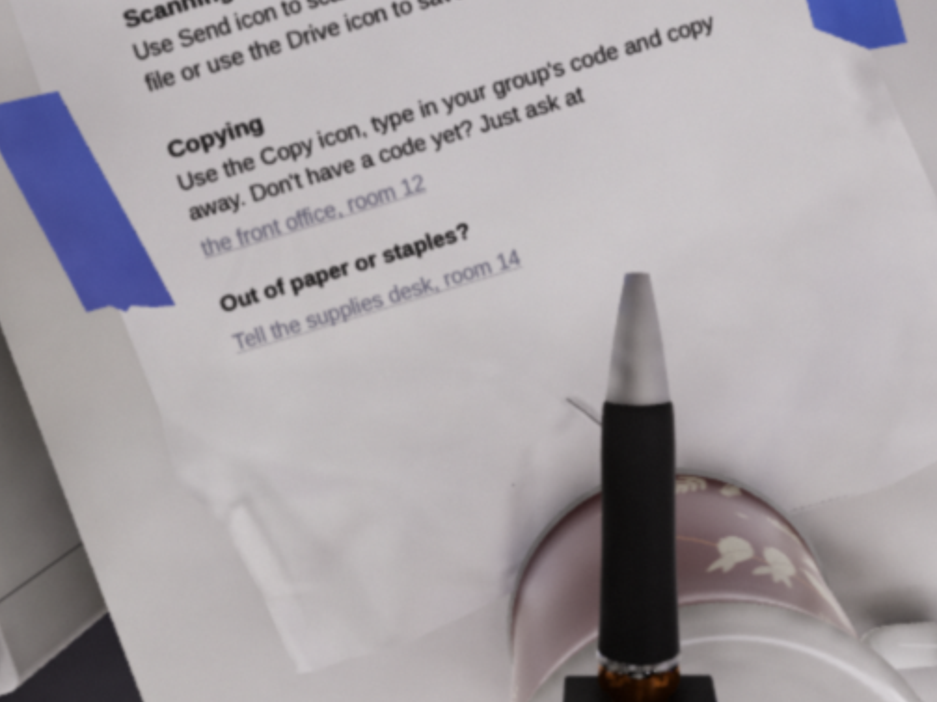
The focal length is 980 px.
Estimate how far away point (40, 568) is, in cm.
28.0
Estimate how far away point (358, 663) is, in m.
0.28
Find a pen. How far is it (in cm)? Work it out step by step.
Location: (636, 354)
Edge pixels: (601, 547), (675, 547)
Size in the image = 675 − 601 = 74 px
Actual size ≈ 1.0 cm
Distance from the camera = focal length × actual size ÷ size in the image = 980 × 1.0 ÷ 74 = 13.2 cm
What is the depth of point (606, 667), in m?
0.14
